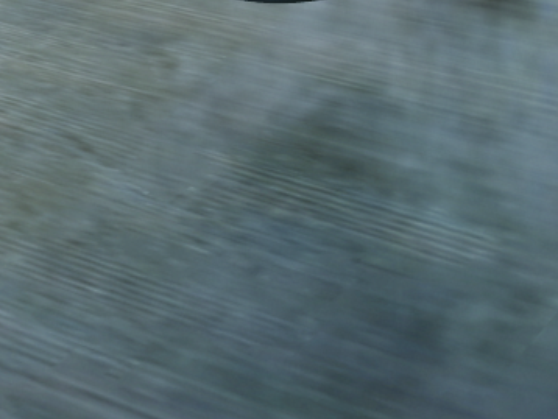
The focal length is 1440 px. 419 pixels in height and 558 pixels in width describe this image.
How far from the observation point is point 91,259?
455mm

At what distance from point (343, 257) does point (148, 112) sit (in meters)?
0.130

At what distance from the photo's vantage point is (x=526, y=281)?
42.9cm

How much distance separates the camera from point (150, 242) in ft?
1.515

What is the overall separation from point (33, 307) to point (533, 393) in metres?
0.150

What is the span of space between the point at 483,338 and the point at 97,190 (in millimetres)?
154

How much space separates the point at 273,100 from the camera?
548 millimetres

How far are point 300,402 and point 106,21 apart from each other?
287 mm

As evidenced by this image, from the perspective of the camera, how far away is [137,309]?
42.9 cm

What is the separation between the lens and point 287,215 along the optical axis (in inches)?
18.56

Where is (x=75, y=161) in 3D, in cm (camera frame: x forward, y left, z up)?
(51.3, 7.1, 1.7)

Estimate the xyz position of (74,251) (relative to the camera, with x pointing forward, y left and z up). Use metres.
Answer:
(0.460, 0.064, -0.013)

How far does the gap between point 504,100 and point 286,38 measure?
0.107 m

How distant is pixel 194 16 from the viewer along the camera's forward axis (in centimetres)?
62.6

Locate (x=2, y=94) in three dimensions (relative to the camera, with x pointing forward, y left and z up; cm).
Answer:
(56.6, 10.6, 4.5)

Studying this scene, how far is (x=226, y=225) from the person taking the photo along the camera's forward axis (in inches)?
18.44

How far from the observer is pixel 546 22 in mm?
600

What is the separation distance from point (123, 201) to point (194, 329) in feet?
0.269

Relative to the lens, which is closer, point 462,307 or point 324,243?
point 462,307
